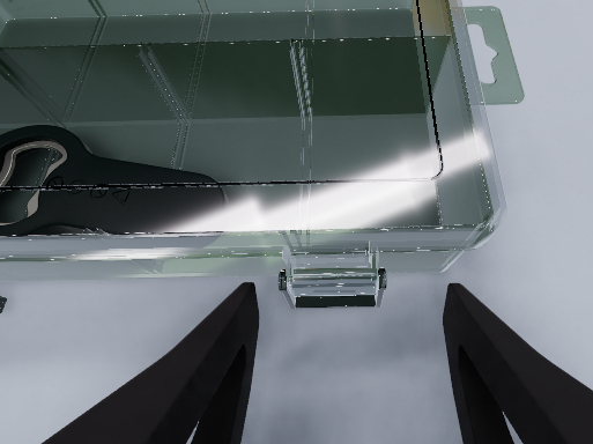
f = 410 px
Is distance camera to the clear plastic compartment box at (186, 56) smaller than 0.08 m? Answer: No
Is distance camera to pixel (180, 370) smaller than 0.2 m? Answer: Yes
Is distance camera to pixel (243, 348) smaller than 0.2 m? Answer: Yes
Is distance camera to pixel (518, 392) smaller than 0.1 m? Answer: Yes
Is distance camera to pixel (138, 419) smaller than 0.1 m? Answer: Yes
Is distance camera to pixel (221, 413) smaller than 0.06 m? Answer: No
